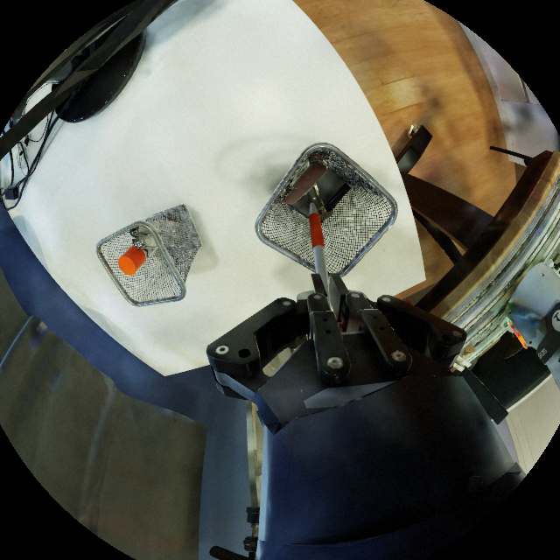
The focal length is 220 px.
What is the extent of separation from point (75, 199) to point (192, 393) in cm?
67.7

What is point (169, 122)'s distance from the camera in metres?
0.20

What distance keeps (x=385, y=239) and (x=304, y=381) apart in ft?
0.93

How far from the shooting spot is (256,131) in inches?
8.42

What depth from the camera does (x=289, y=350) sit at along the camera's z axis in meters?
1.04

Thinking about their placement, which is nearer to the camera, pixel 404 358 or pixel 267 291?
pixel 404 358

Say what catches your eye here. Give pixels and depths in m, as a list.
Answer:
- grey mesh organiser (329, 180): 0.247 m

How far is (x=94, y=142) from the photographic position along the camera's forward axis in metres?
0.19

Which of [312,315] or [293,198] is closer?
[312,315]

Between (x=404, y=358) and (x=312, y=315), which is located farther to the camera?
(x=312, y=315)

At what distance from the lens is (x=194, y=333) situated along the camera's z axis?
43.3 cm

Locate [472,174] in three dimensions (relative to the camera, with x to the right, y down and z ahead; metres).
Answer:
(1.106, -0.604, 0.785)

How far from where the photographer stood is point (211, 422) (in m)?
0.64

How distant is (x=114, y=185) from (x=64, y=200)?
150 millimetres

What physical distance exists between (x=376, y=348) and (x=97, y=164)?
406 mm

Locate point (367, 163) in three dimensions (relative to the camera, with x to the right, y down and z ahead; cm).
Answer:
(11.1, -14.8, 23.1)

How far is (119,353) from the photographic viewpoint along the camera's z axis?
0.48 metres

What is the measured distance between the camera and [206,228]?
291 mm
